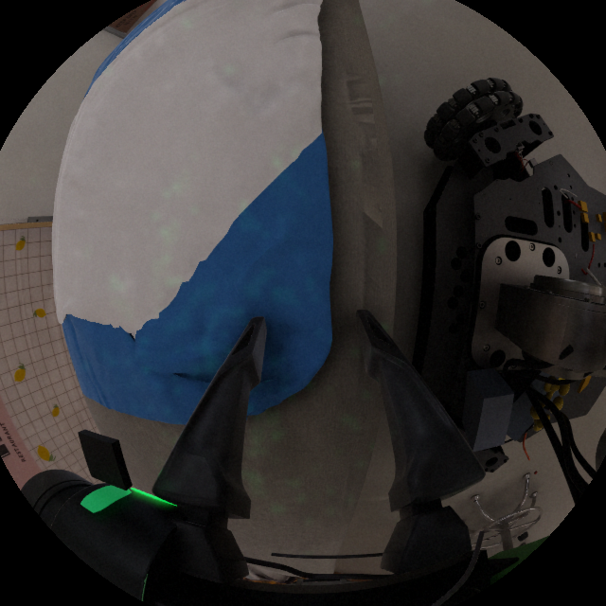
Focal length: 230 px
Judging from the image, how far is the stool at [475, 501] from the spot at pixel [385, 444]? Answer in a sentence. Taking depth into account, the stool at [475, 501] and the spot at pixel [385, 444] are 409 mm apart.
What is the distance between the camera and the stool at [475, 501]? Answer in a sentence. The camera sees the stool at [475, 501] at a depth of 369 mm.
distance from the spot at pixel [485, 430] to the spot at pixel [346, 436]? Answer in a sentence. The vector from the spot at pixel [485, 430] to the spot at pixel [346, 436] has a length of 219 mm.
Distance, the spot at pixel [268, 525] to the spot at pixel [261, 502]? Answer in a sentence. Going straight from the spot at pixel [268, 525] to the spot at pixel [261, 502] covers 51 mm.
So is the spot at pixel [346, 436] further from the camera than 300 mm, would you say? no
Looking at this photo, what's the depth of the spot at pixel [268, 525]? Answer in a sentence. The z-distance from the camera to the spot at pixel [268, 525] is 148 mm.
